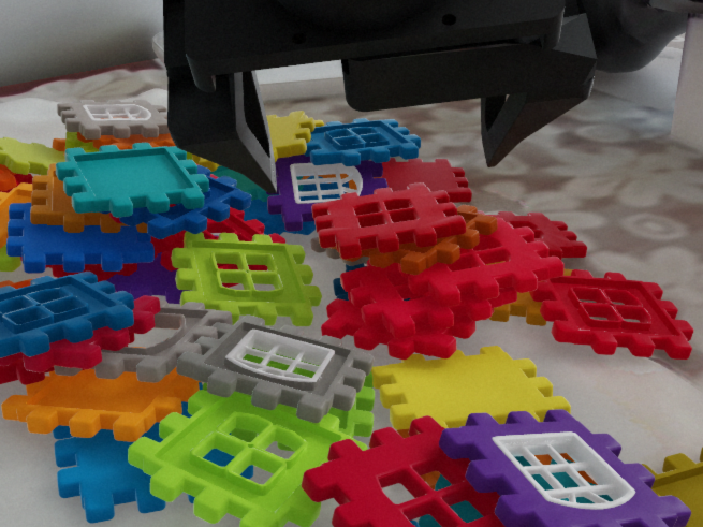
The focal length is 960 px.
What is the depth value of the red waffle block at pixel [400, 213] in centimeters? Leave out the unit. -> 38.1
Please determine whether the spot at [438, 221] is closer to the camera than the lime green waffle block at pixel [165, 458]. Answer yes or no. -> No.
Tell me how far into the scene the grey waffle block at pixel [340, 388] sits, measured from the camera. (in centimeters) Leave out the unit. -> 30.0
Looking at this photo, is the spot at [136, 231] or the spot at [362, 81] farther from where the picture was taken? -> spot at [136, 231]
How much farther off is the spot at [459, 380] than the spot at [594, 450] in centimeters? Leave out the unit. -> 4.6
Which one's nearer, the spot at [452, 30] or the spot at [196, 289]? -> spot at [452, 30]
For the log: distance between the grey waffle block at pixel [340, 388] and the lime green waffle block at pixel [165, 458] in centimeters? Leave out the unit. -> 5.9
